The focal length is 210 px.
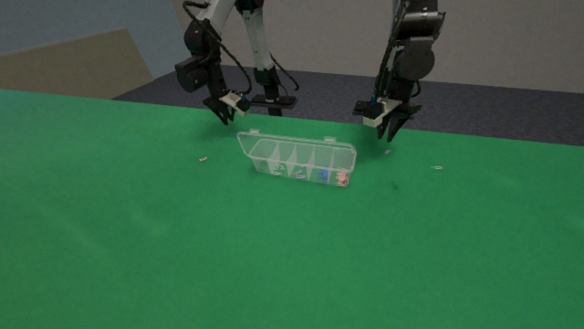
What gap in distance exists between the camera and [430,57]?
37.5 cm

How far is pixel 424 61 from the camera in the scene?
38.0 centimetres

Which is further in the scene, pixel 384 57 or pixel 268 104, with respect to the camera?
pixel 268 104

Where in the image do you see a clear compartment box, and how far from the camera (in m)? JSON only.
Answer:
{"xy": [338, 167], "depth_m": 0.481}

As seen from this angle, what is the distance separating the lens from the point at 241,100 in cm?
63.5

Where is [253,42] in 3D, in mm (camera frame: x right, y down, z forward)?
(-138, -432, 753)

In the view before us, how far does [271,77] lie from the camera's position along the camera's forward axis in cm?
83.4

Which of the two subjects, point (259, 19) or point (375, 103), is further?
point (259, 19)

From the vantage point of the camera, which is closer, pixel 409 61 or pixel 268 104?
pixel 409 61

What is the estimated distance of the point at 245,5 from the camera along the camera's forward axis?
2.249 feet

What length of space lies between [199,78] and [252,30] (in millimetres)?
297

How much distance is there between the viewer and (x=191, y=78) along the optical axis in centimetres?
54.7

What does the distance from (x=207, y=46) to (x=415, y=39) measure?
48.2 centimetres

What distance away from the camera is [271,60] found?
2.688 feet

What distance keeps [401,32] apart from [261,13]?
48.7 centimetres

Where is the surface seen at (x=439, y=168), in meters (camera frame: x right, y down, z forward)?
(0.384, 0.011, 0.553)

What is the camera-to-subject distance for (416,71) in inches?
15.35

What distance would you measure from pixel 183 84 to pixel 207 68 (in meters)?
0.081
